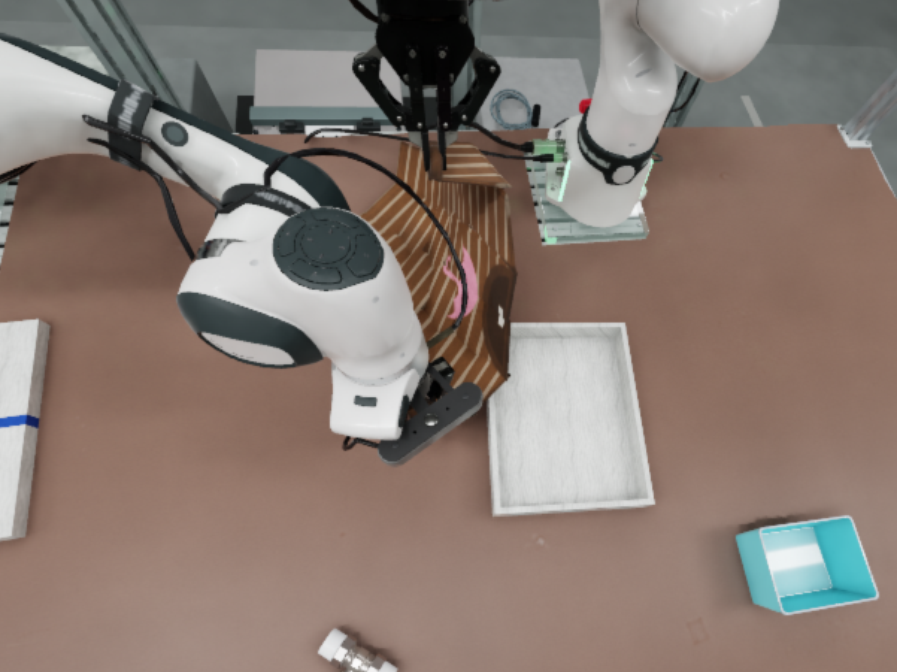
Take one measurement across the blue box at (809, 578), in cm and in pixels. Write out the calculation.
True span ≈ 12.3 cm
Opposite edges: (799, 522), (815, 610)
Span in pixels = √((815 − 799)² + (610 − 522)²) = 89 px
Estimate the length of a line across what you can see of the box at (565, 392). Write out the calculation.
True span ≈ 28.8 cm
Opposite edges: (561, 322), (573, 512)
Span in pixels = √((573 − 561)² + (512 − 322)²) = 190 px
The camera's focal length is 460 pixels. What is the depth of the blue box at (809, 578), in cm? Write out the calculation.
Distance = focal length × true span ÷ span in pixels = 460 × 12.3 ÷ 89 = 63.6 cm
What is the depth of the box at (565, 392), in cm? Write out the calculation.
Distance = focal length × true span ÷ span in pixels = 460 × 28.8 ÷ 190 = 69.7 cm
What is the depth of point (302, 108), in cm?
133.8
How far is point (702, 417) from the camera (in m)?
0.75
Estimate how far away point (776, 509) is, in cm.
71.6
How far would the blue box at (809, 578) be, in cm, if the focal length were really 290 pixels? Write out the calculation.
Distance = focal length × true span ÷ span in pixels = 290 × 12.3 ÷ 89 = 40.1 cm
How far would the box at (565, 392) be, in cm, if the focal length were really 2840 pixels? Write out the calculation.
Distance = focal length × true span ÷ span in pixels = 2840 × 28.8 ÷ 190 = 430.5 cm
